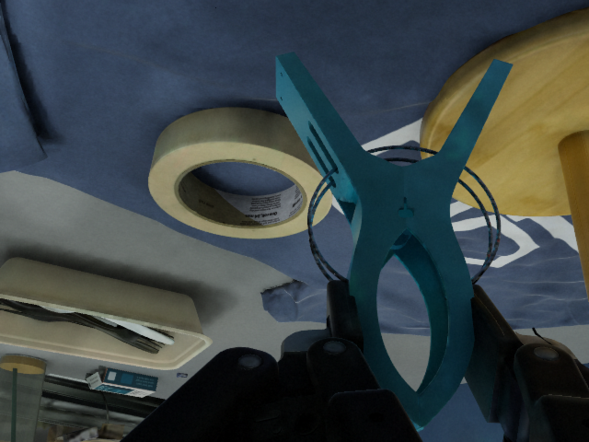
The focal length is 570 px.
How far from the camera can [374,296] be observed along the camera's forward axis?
0.154 metres

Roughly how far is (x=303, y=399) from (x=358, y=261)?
0.050m

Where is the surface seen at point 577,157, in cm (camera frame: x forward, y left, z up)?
(29.0, -14.4, 3.2)

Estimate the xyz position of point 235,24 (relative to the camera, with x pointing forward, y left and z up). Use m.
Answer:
(0.264, 0.028, 0.091)

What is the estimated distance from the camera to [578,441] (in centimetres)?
8.9

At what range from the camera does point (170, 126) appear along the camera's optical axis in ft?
1.075

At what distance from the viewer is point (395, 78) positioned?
288mm

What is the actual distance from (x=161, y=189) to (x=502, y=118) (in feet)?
0.650

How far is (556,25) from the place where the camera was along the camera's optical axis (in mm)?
245

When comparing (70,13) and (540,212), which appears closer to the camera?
(70,13)

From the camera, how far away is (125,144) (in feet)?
1.156

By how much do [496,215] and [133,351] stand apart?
1.809 feet

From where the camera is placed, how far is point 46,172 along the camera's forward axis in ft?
1.265

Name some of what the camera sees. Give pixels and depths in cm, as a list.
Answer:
- black plastic fork [131, 336]: 61.7 cm
- small teal box [141, 387]: 89.5 cm
- teal clip [432, 252]: 16.0 cm

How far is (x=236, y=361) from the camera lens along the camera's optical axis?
0.117 m

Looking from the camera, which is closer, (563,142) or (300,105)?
(300,105)

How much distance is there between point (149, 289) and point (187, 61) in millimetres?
322

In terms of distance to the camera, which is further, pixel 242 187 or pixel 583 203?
pixel 242 187
